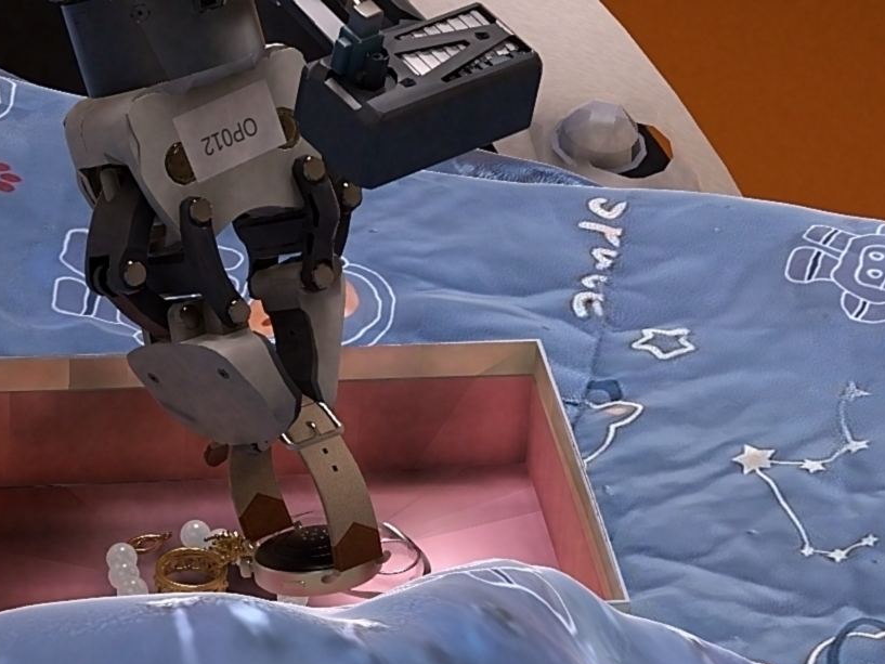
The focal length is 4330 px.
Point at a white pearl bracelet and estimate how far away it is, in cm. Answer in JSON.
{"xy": [124, 573], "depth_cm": 139.3}
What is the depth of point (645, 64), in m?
2.307
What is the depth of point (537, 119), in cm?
216.7
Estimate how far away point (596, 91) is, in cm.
221.4
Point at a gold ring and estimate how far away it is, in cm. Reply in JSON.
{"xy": [186, 554], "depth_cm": 140.5}
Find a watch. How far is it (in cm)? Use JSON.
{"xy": [256, 491], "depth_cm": 137.2}
